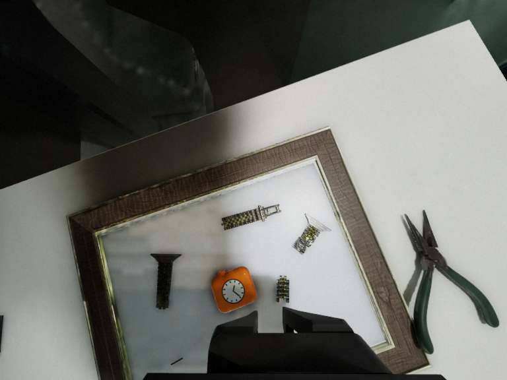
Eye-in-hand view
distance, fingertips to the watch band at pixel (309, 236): 0.08 meters
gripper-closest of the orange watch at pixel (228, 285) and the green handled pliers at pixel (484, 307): the orange watch
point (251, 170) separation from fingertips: 0.14 meters
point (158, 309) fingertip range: 0.12 meters
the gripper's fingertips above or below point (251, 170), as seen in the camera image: below
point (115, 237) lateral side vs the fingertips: left
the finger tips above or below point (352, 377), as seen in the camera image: above
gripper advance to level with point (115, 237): 0.04 meters
